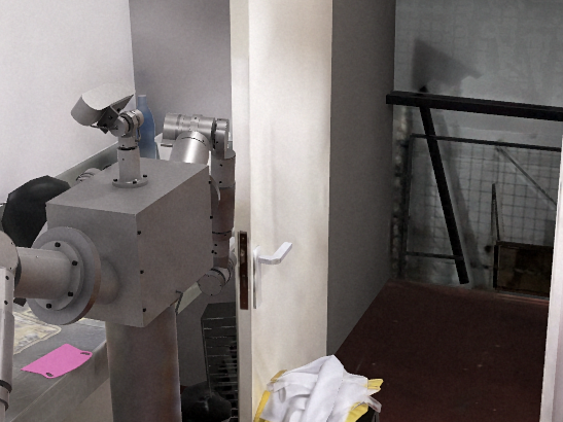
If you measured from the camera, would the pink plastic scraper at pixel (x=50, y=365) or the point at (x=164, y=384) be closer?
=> the point at (x=164, y=384)
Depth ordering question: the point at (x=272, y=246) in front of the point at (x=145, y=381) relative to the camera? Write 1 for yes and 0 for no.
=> 0
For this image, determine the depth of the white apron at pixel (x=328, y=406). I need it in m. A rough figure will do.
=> ~2.8 metres
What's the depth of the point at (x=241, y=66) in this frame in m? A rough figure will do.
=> ~2.6 metres
